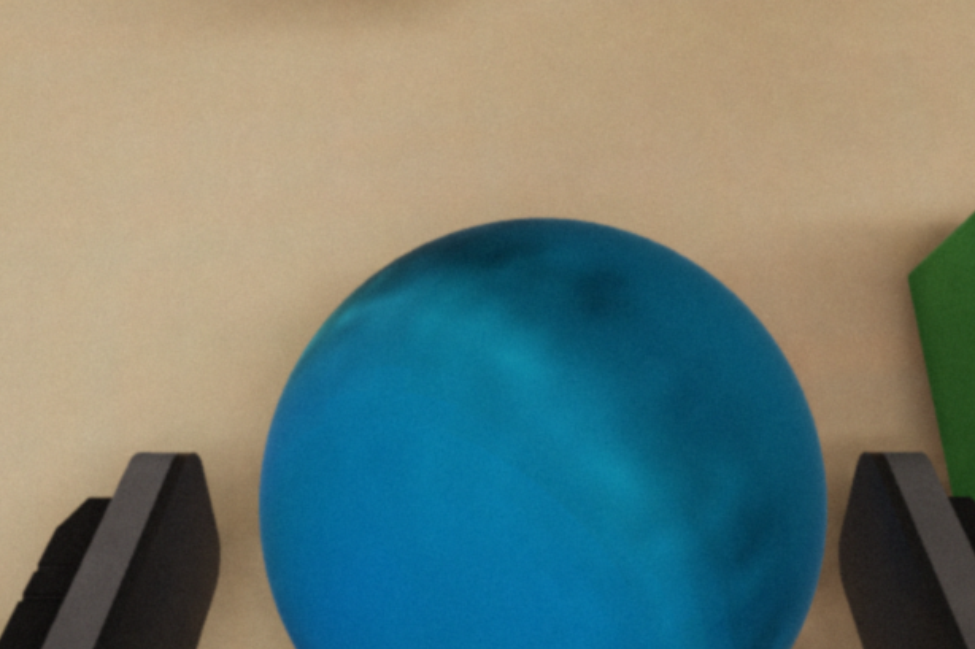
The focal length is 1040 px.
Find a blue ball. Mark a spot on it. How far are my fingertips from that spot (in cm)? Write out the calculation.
Where the fingertips would meet: at (529, 479), depth ≈ 13.6 cm
Blue ball: at (524, 457), depth ≈ 9.6 cm
Forward = object depth - fingertip depth = 9.6 - 13.6 = -4.0 cm
Right of the fingertips ≈ -0.1 cm
Down from the fingertips ≈ -0.9 cm
Distance = √(forward² + right² + down²) = √((-4.0)² + (-0.1)² + (-0.9)²) = 4.1 cm
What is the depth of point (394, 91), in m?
0.181
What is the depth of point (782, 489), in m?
0.105
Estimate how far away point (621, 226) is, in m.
0.173
